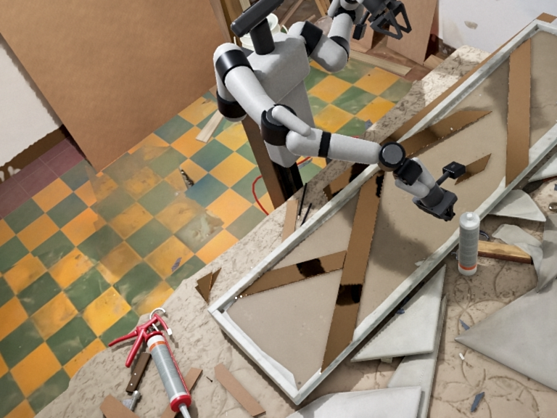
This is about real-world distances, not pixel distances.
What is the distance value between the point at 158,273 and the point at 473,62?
177.0 cm

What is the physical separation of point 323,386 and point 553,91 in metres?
1.175

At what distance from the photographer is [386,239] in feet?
5.350

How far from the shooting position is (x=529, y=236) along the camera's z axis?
1.601m

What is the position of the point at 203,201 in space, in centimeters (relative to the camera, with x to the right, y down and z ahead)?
(-41.0, -4.2, 319.0)

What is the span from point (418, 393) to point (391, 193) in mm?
598

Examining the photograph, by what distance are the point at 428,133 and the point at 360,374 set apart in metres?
0.787

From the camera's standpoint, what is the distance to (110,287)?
295.6cm

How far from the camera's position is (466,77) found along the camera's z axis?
2068 millimetres

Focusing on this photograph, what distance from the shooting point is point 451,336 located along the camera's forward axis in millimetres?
1478

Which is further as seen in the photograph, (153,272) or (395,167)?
(153,272)

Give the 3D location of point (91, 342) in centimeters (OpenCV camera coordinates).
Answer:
(-88.8, 63.4, 276.5)

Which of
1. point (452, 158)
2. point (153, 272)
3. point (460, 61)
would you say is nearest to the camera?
point (452, 158)

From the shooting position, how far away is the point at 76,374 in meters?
1.664

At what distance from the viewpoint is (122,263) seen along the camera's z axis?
119.61 inches

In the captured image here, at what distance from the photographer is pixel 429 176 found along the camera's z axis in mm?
1408

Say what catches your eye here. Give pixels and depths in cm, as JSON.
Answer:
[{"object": "framed panel", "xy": [286, 326], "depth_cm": 152.6}, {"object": "offcut", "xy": [251, 406], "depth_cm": 147.5}, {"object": "long brown strip", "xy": [519, 133], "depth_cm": 175.9}, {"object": "pale triangular slab", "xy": [399, 342], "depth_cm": 145.3}]

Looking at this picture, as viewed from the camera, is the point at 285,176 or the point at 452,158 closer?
the point at 452,158
